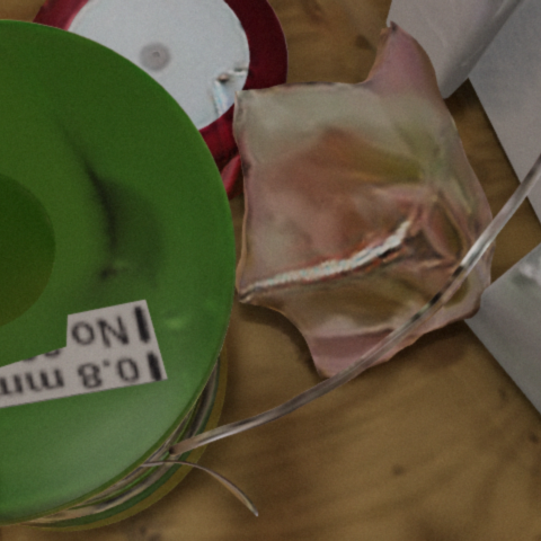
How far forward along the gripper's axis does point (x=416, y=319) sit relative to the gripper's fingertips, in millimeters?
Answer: Approximately 66mm
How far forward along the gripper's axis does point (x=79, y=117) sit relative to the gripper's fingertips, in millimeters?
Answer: Approximately 56mm
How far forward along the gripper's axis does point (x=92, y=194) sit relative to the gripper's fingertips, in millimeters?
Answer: Approximately 48mm
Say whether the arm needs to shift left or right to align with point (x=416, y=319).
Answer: Right
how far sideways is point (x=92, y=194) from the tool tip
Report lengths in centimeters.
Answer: 2.9cm to the left
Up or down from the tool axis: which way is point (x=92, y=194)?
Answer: Up
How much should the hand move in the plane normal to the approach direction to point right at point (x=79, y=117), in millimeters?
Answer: 32mm to the left, 53mm up
